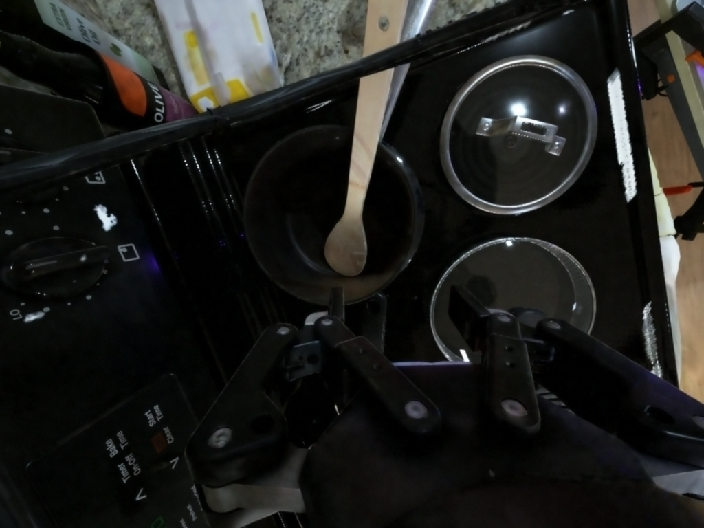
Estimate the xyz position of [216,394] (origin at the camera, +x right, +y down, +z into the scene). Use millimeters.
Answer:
(-148, 143, 294)

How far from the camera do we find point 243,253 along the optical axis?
0.41 meters

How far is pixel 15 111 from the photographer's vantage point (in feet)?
0.67

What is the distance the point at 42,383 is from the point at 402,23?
34.6cm

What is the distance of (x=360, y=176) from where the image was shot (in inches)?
10.45

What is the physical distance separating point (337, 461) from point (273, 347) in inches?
1.88

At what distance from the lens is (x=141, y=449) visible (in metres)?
0.23

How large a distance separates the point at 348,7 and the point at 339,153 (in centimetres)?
22.5

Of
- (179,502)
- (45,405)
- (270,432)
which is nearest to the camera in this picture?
(270,432)

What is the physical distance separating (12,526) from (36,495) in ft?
0.05

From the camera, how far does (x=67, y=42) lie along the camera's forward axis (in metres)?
0.28

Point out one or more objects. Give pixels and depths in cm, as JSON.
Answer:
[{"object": "stove knob", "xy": [37, 273], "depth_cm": 17.8}, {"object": "clear glass lid", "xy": [518, 121], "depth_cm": 28.4}, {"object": "wooden spoon", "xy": [352, 240], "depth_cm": 33.4}]

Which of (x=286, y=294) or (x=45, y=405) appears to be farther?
(x=286, y=294)

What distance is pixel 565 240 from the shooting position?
361 millimetres

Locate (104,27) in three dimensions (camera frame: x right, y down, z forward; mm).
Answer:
(-394, -375, 426)

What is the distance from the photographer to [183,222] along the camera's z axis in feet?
1.19

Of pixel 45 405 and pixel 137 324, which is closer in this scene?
pixel 45 405

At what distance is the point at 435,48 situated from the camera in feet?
0.33
